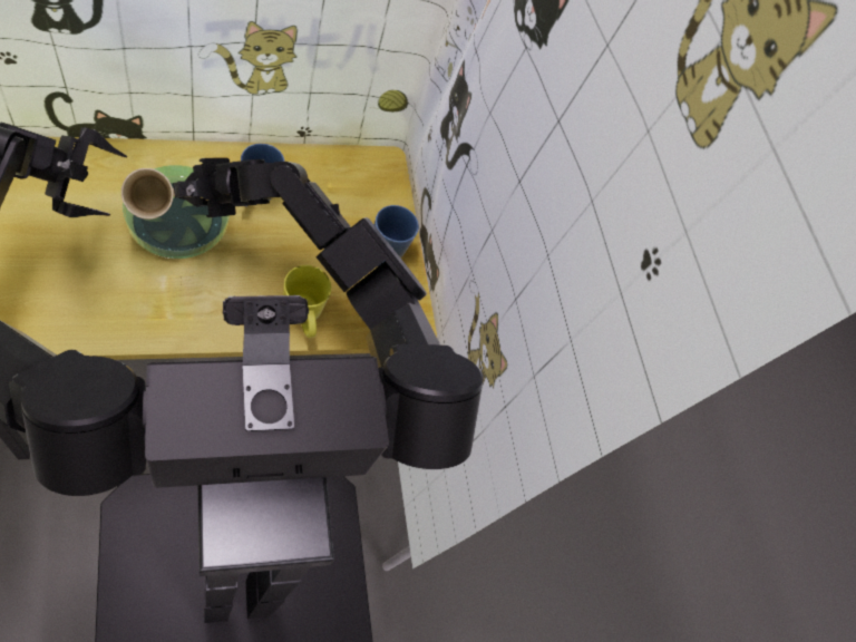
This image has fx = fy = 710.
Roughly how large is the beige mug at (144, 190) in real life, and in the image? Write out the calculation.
Actual size ~ 8.9 cm
Edges: (128, 175), (166, 212)
Size in the image = sqrt((166 - 128)**2 + (212 - 175)**2) = 53 px
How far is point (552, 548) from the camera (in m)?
2.047
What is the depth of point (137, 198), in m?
1.340
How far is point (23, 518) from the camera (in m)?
1.841
